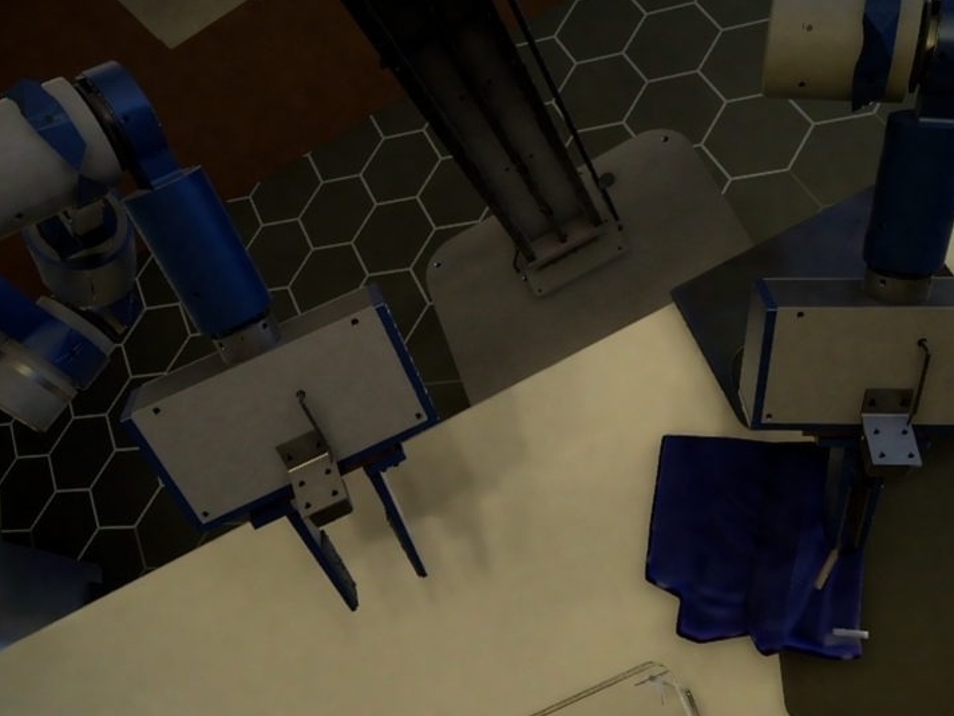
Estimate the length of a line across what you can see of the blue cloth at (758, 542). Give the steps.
Actual size ≈ 15.2 cm
Edges: (754, 643), (763, 440)
Size in pixels = √((763 - 754)² + (643 - 440)²) = 203 px
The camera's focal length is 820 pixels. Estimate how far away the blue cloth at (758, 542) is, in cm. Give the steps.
Distance from the camera = focal length · actual size / size in pixels = 820 · 15.2 / 203 = 61.4 cm
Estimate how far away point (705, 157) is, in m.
1.794
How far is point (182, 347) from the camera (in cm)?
216.1
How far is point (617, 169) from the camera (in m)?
1.418
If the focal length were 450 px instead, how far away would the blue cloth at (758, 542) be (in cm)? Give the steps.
Distance from the camera = focal length · actual size / size in pixels = 450 · 15.2 / 203 = 33.7 cm
